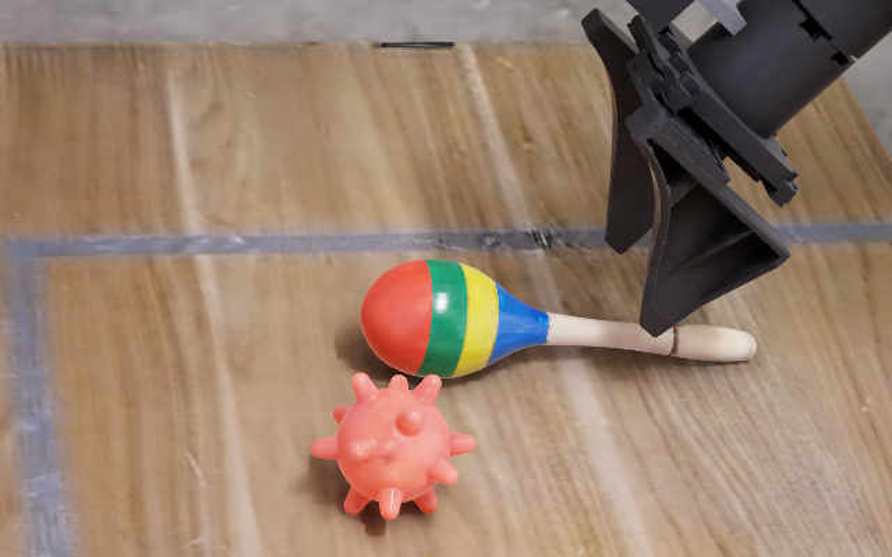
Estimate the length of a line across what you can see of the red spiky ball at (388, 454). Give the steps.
True span: about 7.3 cm
Edges: (351, 515), (437, 376)
Span in the image = sqrt((437 - 351)^2 + (515 - 376)^2) = 163 px
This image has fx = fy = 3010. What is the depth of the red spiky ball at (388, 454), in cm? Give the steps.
Distance = focal length * true span / span in the image = 3010 * 7.3 / 163 = 134.8 cm
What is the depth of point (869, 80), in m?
1.821
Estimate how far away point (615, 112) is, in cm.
145.2
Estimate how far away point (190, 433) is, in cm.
138.9
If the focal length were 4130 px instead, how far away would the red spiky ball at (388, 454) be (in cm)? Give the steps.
Distance = focal length * true span / span in the image = 4130 * 7.3 / 163 = 185.0 cm
